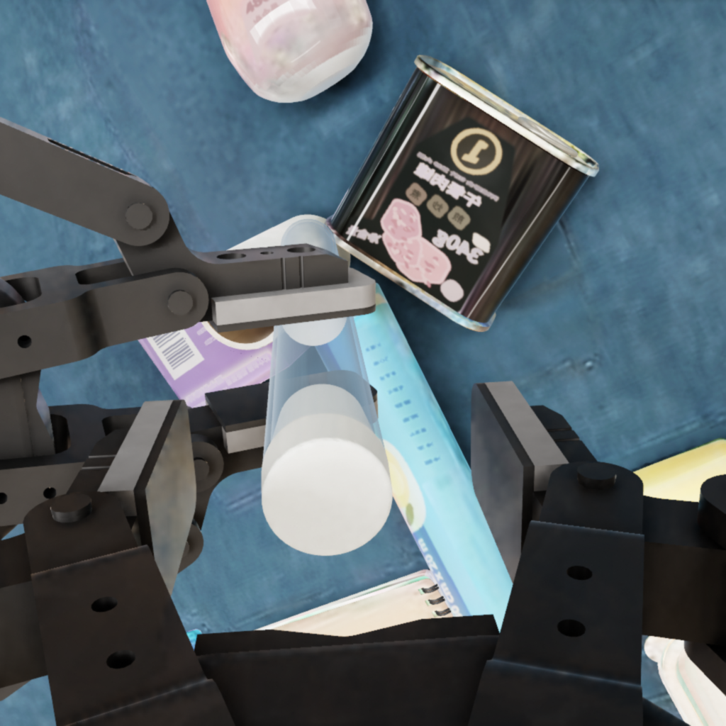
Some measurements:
Which has the lower depth value, the spot at column 227, row 667 or the spot at column 395, row 286? Answer in a sentence.
Between the spot at column 227, row 667 and the spot at column 395, row 286, the one that comes first in depth is the spot at column 227, row 667.
Please identify which of the clear cylinder near column 332, row 355 and the black tin can near column 486, row 194 is nearest the camera. Answer in a sentence.
Weighing the clear cylinder near column 332, row 355 against the black tin can near column 486, row 194 for camera distance, the nearer is the clear cylinder.
what depth is the spot at column 313, row 190 at
Answer in a sentence.
In camera coordinates, the spot at column 313, row 190 has a depth of 45.5 cm.
Which is the more distant of the spot at column 130, row 313 and the spot at column 308, row 598? Answer in a sentence.
Of the spot at column 130, row 313 and the spot at column 308, row 598, the one with the larger depth is the spot at column 308, row 598.
How far off is the spot at column 20, row 88 from whoever took this picture? Answer in a sentence.
Seen from the camera, the spot at column 20, row 88 lies at a depth of 48.1 cm.
Let me know the depth of the spot at column 116, row 648. Answer in a sentence.
The spot at column 116, row 648 appears at a camera distance of 7.5 cm.
Q: distance between the clear cylinder near column 332, row 355 and the black tin can near column 486, row 194? Answer in a sentence.
Taking depth into account, the clear cylinder near column 332, row 355 and the black tin can near column 486, row 194 are 23.9 cm apart.
